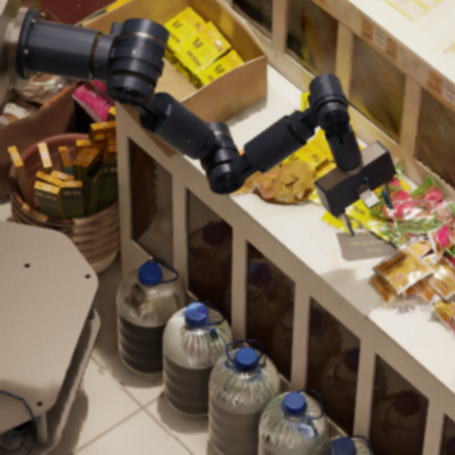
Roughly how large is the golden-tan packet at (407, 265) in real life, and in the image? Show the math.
Actual size ≈ 8.6 cm
Opposite edges: (388, 281), (419, 257)
Size in the image = √((419 − 388)² + (281 − 257)²) = 39 px
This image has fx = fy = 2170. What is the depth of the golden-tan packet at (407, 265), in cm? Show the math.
Depth = focal length × actual size / size in the image = 2170 × 8.6 / 39 = 478.5 cm
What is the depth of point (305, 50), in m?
4.800
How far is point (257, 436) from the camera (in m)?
4.937
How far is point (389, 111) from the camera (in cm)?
465.9
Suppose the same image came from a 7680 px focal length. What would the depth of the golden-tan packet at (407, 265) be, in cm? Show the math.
Depth = focal length × actual size / size in the image = 7680 × 8.6 / 39 = 1693.5 cm
